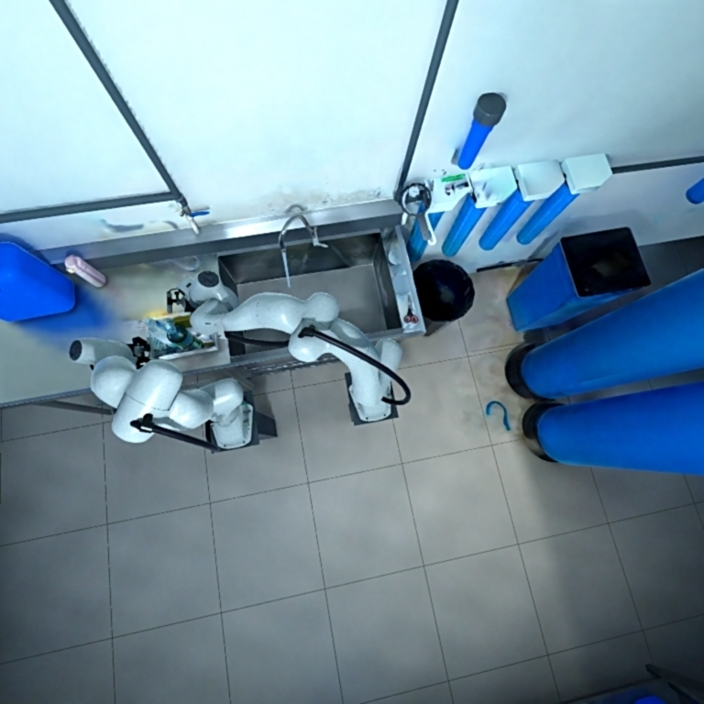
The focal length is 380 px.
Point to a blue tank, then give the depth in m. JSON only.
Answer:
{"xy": [656, 416], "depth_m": 1.586}

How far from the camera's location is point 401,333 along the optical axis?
1796 mm

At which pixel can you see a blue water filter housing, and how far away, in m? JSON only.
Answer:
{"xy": [533, 229], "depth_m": 2.098}

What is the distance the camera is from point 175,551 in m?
2.341

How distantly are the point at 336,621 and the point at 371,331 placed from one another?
1.738 meters

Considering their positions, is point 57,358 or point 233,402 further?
point 57,358

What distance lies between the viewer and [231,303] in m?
1.337

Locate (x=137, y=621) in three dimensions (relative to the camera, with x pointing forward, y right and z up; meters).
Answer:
(2.245, -1.250, -1.571)

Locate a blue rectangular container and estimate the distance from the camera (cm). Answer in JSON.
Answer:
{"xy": [562, 279], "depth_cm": 208.8}

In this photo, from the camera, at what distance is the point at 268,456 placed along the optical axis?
249.6cm

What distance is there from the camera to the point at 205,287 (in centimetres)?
127.6

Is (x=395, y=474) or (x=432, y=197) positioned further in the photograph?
(x=395, y=474)

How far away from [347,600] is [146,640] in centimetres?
118.2

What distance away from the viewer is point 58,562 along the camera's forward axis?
90.43 inches

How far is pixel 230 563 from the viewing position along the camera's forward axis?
2.340m

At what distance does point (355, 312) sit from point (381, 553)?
1504 mm

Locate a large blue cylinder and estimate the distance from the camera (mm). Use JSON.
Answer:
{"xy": [659, 344], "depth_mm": 1515}

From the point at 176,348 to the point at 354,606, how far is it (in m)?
1.840

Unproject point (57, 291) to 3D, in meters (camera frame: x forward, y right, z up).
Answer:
(1.626, -1.247, 0.254)

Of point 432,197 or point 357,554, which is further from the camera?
point 357,554

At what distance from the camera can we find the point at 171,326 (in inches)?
58.35
